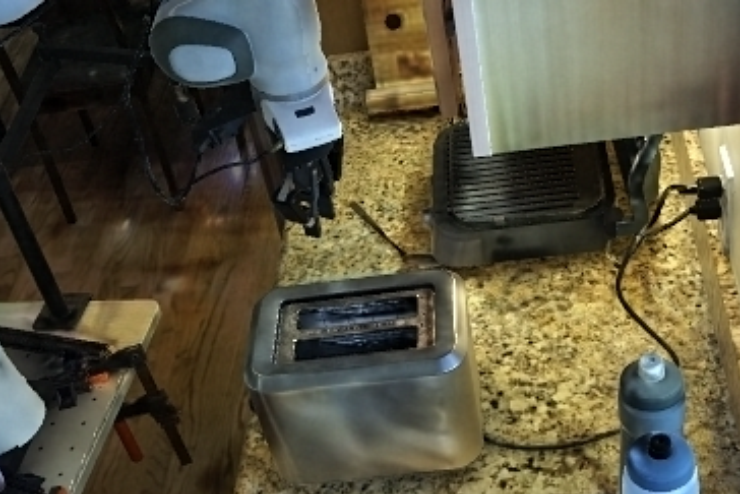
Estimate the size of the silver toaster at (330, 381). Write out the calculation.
Real span: about 26.6 cm
Endpoints: (248, 391), (477, 366)
Span in the image = sqrt((477 - 248)^2 + (391 - 366)^2) = 230 px
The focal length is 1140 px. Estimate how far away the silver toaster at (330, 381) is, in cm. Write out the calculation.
Distance from the camera = focal length * real span / span in the image = 1140 * 26.6 / 230 = 131.8 cm
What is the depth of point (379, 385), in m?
1.291
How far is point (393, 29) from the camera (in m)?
1.939
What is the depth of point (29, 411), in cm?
162.6
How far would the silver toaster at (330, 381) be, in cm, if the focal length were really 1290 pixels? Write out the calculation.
Distance from the camera = focal length * real span / span in the image = 1290 * 26.6 / 230 = 149.2 cm
